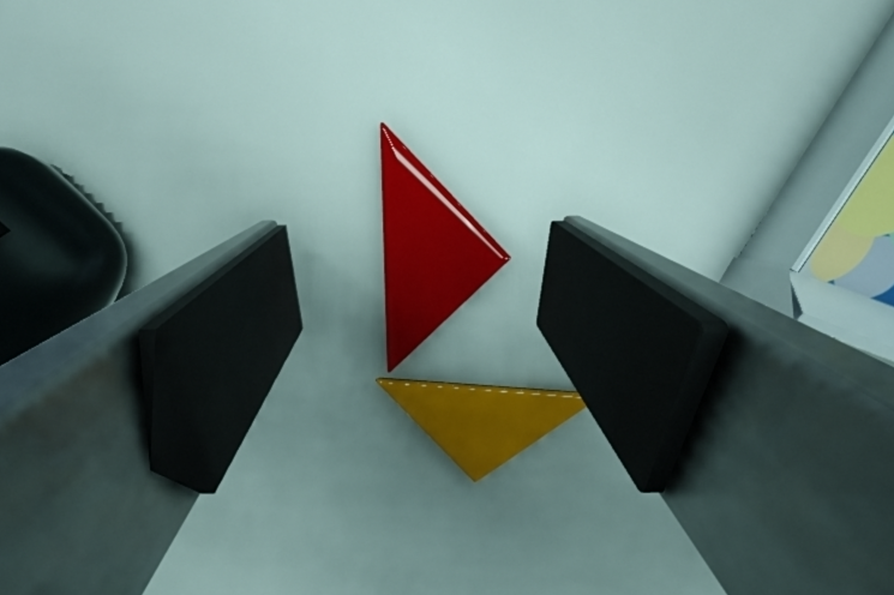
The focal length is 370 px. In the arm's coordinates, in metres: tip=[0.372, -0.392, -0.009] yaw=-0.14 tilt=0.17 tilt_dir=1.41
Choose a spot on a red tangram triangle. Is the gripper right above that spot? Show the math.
Red tangram triangle: at (435, 268)
Going straight down, the gripper lands at: (418, 259)
Offset right in the image ≈ 0.005 m
Offset up in the image ≈ -0.002 m
Image right, in the arm's axes = (cos(yaw), sin(yaw)) = (cos(-0.14), sin(-0.14)) = (0.990, -0.140)
Image up, in the arm's axes = (-sin(yaw), cos(yaw)) = (0.140, 0.990)
Move = offset right × image right + offset up × image up = 0.005 × (0.990, -0.140) + (-0.002) × (0.140, 0.990) = (0.005, -0.003) m
New position = tip + move = (0.372, -0.392) + (0.005, -0.003) = (0.377, -0.395) m
Distance to move = √(0.005² + (-0.003)²) = 0.006 m
Lined up (within 0.02 m)? 0.006 < 0.02, so yes
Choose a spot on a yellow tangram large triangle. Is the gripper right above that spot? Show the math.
Yellow tangram large triangle: at (463, 424)
Going straight down, the gripper lands at: (418, 259)
Offset right in the image ≈ 0.016 m
Offset up in the image ≈ -0.061 m
Image right, in the arm's axes = (cos(yaw), sin(yaw)) = (cos(-0.14), sin(-0.14)) = (0.990, -0.140)
Image up, in the arm's axes = (-sin(yaw), cos(yaw)) = (0.140, 0.990)
Move = offset right × image right + offset up × image up = 0.016 × (0.990, -0.140) + (-0.061) × (0.140, 0.990) = (0.007, -0.063) m
New position = tip + move = (0.372, -0.392) + (0.007, -0.063) = (0.379, -0.455) m
Distance to move = √(0.007² + (-0.063)²) = 0.063 m
Lined up (within 0.02 m)? 0.063 ≥ 0.02, so no
